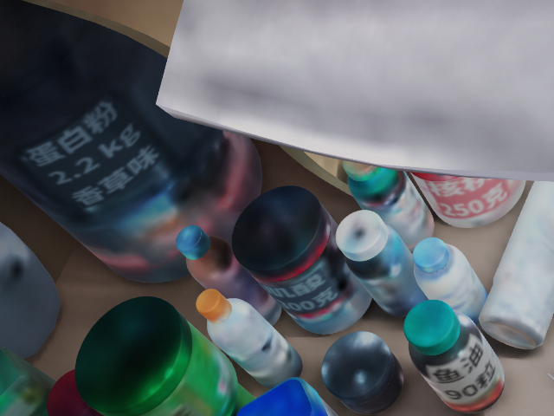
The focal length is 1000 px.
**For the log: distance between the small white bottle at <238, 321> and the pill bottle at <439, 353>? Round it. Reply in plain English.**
I get 17 centimetres.

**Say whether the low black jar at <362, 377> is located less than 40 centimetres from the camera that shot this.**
No.

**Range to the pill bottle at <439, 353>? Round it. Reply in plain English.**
Close to 72 centimetres.

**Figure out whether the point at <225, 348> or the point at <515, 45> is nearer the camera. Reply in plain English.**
The nearer one is the point at <515, 45>.

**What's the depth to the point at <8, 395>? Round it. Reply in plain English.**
Estimated at 82 centimetres.

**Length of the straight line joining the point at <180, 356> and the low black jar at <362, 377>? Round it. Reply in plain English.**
My estimate is 16 centimetres.

